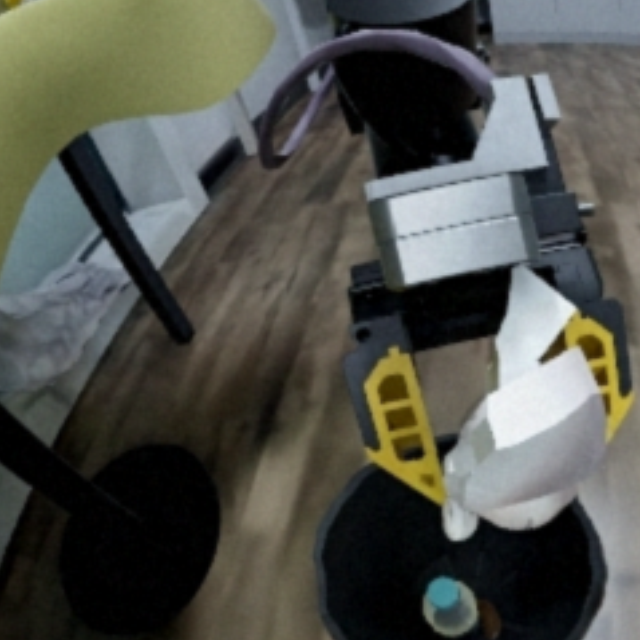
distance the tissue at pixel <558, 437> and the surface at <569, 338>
57 mm
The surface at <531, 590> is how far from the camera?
459 mm
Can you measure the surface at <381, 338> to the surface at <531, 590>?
469 mm
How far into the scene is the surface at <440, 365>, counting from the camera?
875 mm
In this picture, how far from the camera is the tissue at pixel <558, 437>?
117 mm
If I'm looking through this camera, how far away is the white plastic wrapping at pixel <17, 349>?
1112 mm
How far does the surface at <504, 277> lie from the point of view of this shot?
175 mm
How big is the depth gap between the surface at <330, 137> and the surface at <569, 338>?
1728 mm
